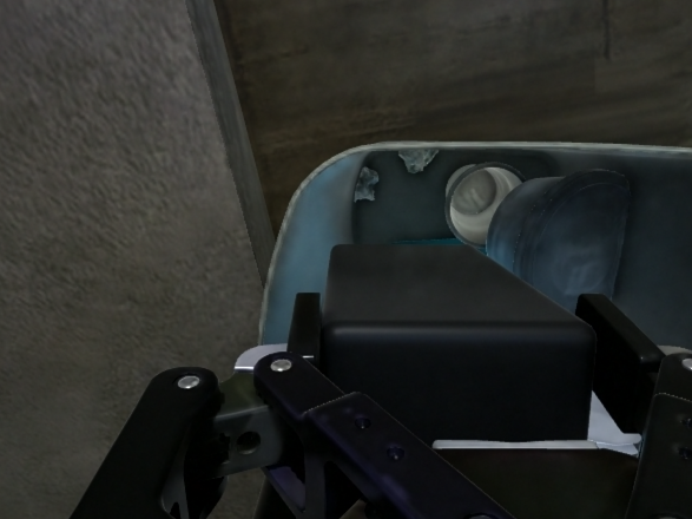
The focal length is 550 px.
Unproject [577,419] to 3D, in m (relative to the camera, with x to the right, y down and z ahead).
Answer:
(0.062, 0.043, 0.147)

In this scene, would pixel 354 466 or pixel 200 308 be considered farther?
pixel 200 308

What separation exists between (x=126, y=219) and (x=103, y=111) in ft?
0.336

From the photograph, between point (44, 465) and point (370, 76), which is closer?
point (370, 76)

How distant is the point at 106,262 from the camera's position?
1.812 feet

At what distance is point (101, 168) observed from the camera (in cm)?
52.2

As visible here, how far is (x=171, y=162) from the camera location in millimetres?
519

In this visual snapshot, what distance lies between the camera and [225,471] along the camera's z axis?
0.373 feet

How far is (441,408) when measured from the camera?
146 mm

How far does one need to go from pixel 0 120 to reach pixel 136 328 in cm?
23.2

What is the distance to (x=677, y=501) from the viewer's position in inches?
2.94

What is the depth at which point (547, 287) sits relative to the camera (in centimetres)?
40.1

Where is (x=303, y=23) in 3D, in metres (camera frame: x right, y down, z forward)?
(-0.037, -0.207, 0.483)

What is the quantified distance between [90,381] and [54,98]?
29.5 cm

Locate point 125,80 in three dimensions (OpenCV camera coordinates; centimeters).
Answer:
(-19.8, -16.0, 49.6)

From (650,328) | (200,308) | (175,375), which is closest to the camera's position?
(175,375)

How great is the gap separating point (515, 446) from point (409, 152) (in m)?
0.418

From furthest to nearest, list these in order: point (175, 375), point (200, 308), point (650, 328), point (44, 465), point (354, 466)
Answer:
1. point (44, 465)
2. point (200, 308)
3. point (650, 328)
4. point (175, 375)
5. point (354, 466)

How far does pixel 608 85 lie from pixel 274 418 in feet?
1.623

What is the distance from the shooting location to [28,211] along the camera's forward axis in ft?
1.761

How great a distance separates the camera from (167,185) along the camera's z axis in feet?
1.726

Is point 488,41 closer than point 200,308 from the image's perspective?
Yes

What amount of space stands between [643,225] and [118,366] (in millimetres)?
520
